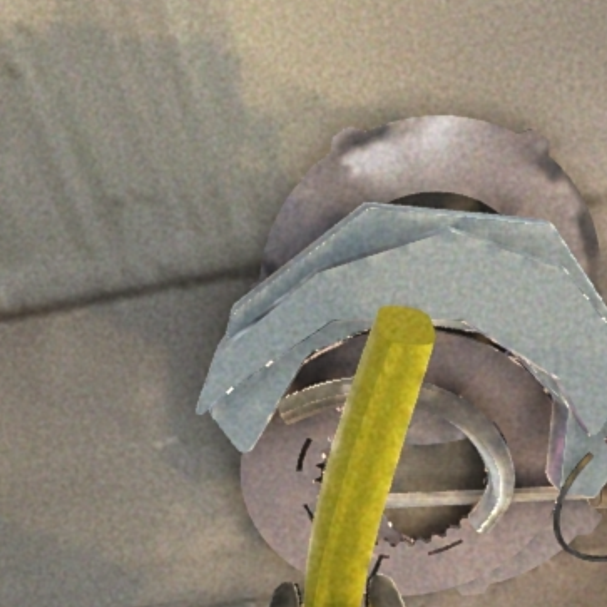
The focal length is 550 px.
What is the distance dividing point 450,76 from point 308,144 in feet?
0.139

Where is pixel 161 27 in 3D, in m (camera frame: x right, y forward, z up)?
(-0.036, 0.150, 0.071)

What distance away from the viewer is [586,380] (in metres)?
0.139

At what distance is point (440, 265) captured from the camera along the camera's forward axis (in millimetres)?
135

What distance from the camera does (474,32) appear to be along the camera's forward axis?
14.4 centimetres

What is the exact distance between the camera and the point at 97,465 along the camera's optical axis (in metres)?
0.194

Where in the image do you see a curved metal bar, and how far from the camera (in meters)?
[497,469], 0.161 meters

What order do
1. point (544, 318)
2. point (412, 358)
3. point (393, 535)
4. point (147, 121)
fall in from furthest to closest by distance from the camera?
point (393, 535), point (147, 121), point (544, 318), point (412, 358)

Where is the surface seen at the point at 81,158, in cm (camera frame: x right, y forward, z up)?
(-6.1, 16.2, 4.0)

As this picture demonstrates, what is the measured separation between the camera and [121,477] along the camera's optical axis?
0.640ft

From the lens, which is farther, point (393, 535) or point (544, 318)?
point (393, 535)

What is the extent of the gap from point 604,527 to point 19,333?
0.214 m

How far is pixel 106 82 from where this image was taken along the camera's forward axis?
155 mm

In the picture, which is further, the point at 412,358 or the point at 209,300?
the point at 209,300

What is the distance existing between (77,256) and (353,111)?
0.092 m

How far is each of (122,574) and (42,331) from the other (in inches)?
3.92

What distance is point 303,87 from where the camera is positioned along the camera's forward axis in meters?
0.151

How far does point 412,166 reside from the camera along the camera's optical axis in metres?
0.152

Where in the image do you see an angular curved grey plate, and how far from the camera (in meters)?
[566,346], 0.137 meters
